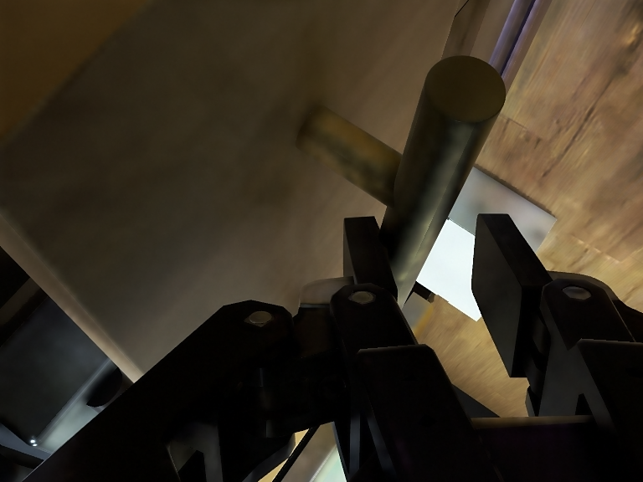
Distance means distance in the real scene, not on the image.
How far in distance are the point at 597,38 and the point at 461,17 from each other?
637mm

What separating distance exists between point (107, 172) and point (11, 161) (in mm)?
17

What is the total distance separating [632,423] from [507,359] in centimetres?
5.7

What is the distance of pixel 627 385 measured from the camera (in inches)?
3.73

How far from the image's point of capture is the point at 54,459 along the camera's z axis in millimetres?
88

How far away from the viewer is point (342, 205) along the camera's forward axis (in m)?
0.215

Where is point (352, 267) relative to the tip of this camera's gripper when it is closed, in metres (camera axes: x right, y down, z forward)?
(-0.018, 0.002, -0.029)

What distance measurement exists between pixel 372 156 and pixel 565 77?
113.0 cm

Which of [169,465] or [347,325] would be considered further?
[347,325]

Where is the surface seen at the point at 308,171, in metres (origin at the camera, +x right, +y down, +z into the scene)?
(-0.003, -0.016, 0.160)

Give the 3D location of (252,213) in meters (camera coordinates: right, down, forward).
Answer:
(-0.014, -0.006, 0.143)

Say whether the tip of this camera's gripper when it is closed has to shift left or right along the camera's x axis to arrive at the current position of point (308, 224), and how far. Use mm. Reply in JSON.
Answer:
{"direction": "left", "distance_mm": 28}

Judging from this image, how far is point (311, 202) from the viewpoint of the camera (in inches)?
7.03

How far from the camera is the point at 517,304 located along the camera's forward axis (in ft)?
0.449

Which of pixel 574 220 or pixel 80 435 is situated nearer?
pixel 80 435

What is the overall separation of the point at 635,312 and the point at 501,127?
128.9 cm

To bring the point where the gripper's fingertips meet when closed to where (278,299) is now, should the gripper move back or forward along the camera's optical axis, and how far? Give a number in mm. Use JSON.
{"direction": "forward", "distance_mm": 42}

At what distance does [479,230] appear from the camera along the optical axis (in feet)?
0.544

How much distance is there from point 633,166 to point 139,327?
1253mm

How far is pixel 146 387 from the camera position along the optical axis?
10.1 centimetres

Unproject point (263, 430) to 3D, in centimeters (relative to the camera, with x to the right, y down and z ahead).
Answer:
(-1.0, 3.3, 12.1)

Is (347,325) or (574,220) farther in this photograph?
(574,220)

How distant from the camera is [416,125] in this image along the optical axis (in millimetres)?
110

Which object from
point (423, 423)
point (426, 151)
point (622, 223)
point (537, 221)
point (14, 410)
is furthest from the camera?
point (537, 221)

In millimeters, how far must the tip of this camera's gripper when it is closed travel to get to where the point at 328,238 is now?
58

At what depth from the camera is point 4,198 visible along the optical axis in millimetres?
71

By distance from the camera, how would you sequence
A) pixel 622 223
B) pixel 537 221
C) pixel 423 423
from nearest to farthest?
pixel 423 423 < pixel 622 223 < pixel 537 221
